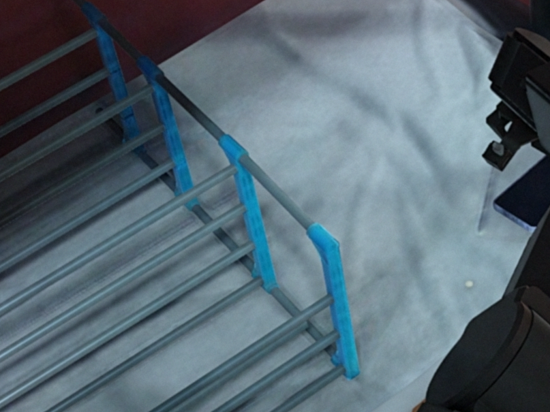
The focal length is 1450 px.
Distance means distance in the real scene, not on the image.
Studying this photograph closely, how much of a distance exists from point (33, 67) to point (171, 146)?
205mm

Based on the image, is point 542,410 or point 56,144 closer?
point 542,410

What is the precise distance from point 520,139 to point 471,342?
590 mm

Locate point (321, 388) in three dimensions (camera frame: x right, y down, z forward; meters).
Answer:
(0.056, 0.219, 1.728)

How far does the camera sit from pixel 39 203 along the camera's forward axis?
71.42 inches

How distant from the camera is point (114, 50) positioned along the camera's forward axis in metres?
1.931

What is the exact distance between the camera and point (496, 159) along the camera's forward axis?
1.745m

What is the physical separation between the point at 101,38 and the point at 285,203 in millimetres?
434

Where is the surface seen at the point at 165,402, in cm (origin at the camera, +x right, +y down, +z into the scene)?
(-11.9, 21.4, 157.1)

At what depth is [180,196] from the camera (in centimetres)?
167.7

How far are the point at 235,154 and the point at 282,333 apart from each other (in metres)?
0.219

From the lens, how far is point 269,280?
1.846m

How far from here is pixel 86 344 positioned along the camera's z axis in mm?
1730

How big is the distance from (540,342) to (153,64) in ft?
2.600

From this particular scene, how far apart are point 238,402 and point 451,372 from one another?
47.8 cm

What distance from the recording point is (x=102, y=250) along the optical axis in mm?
1645

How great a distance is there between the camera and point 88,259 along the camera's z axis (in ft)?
5.382

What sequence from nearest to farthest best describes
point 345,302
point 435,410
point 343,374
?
point 435,410
point 345,302
point 343,374

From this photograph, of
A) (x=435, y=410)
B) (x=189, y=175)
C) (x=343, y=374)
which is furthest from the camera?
(x=189, y=175)

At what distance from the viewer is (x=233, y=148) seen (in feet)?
5.527

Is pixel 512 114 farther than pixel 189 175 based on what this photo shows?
No

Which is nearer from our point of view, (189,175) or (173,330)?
(173,330)

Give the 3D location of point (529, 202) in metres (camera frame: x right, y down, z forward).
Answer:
(0.330, -0.004, 1.865)
